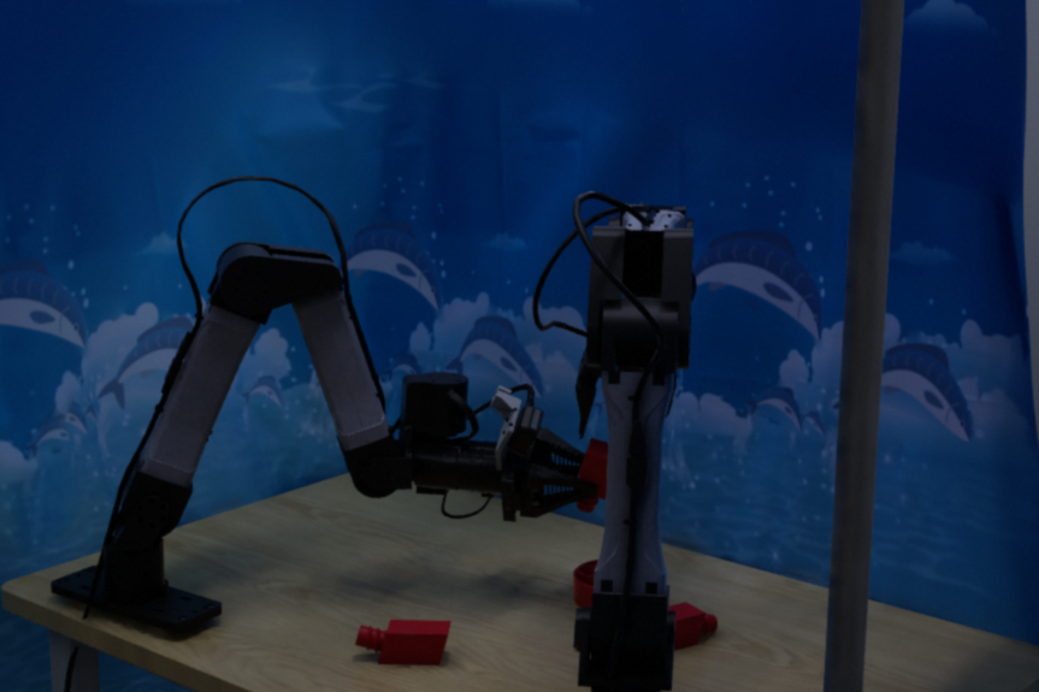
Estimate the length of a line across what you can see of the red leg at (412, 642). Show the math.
Actual size ≈ 9.2 cm
Edge pixels: (355, 642), (445, 642)
Apparent size = 445 - 355 = 90 px
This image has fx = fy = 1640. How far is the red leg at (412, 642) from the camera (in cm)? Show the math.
Distance = focal length · actual size / apparent size = 1640 · 9.2 / 90 = 167.6 cm
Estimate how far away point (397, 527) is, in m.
2.06
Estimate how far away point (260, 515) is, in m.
2.09
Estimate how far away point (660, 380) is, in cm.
143.6
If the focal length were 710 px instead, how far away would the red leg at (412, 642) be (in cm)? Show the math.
Distance = focal length · actual size / apparent size = 710 · 9.2 / 90 = 72.6 cm
